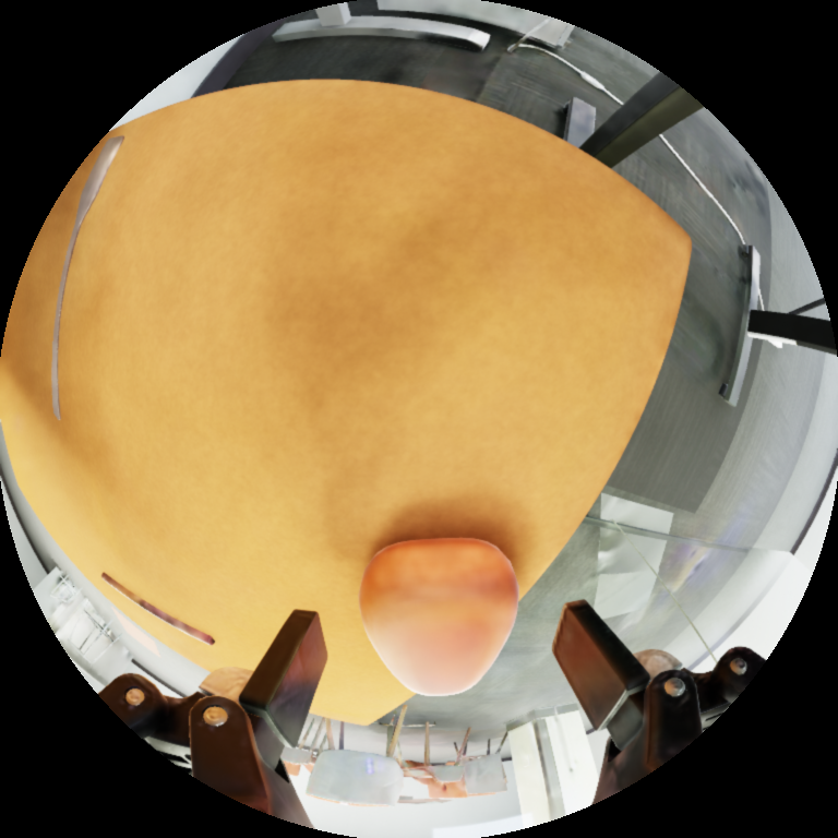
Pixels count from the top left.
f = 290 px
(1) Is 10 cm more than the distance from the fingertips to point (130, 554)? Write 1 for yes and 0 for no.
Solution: 0
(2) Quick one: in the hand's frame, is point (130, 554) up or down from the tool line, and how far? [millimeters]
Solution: 16 mm down.
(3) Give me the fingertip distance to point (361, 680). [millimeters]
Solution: 101 mm.
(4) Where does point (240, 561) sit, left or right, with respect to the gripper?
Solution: Left.
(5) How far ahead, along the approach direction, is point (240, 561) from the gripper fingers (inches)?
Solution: 0.4 in.
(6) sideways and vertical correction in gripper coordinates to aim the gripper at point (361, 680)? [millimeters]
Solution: 39 mm left, 85 mm down.
